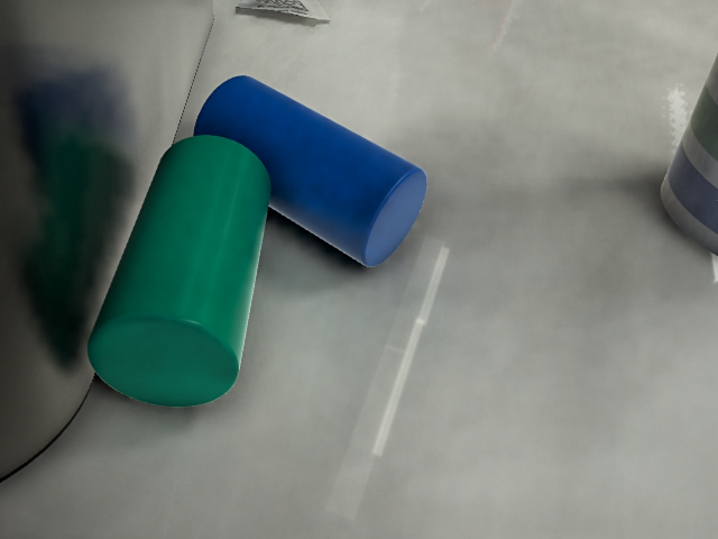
From the camera's viewpoint, the farther of the green cylinder @ 138,344 and the blue cylinder @ 328,161 is the blue cylinder.
The depth at the spot at 111,15 is 13 centimeters.
Comparing how far the spot at 355,528 and the spot at 324,250 are from the camera, the nearer is the spot at 355,528.
In camera coordinates, the spot at 426,40 has a depth of 29 centimeters.
When the spot at 222,257 and the spot at 696,436 are compared by distance to the camera, the closer is the spot at 222,257.
Looking through the camera, the spot at 539,137 is about 25 centimeters away.
As the crow flies, the blue cylinder @ 328,161 to the green cylinder @ 138,344 is 7 centimeters.
